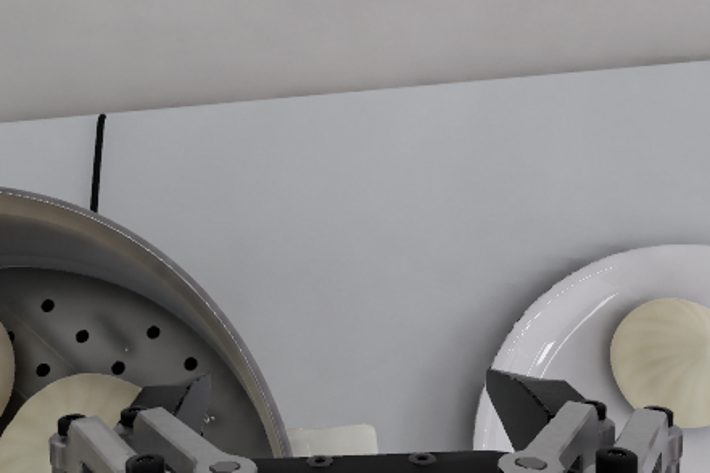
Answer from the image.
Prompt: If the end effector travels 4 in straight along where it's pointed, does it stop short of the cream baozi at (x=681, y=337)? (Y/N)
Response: Y

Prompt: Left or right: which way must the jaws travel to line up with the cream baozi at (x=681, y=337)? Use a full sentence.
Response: The cream baozi at (x=681, y=337) is positioned to the gripper's right.

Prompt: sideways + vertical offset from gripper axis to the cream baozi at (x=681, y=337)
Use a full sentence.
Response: The in-plane displacement from the gripper axis to the cream baozi at (x=681, y=337) amounts to 8.4 in right and 1.5 in down.

